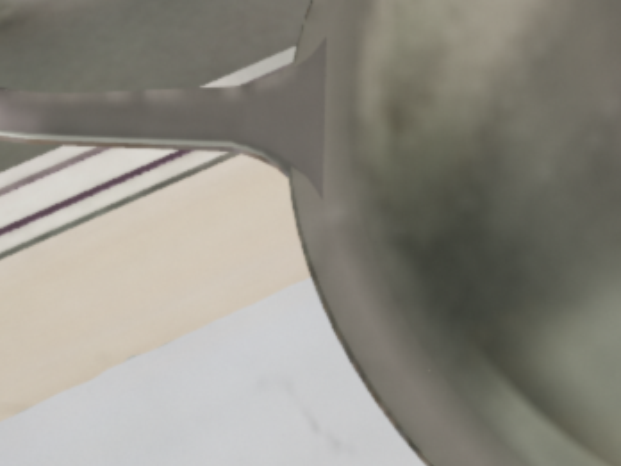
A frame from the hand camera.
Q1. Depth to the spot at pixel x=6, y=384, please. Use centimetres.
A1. around 59.4 cm

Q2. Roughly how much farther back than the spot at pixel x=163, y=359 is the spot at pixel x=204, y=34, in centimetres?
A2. around 95.8 cm

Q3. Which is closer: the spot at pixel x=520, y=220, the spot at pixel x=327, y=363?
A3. the spot at pixel x=520, y=220

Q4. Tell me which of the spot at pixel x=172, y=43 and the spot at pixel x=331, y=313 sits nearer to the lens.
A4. the spot at pixel x=331, y=313

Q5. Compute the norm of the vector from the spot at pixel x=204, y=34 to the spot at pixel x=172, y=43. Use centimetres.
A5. around 3.1 cm

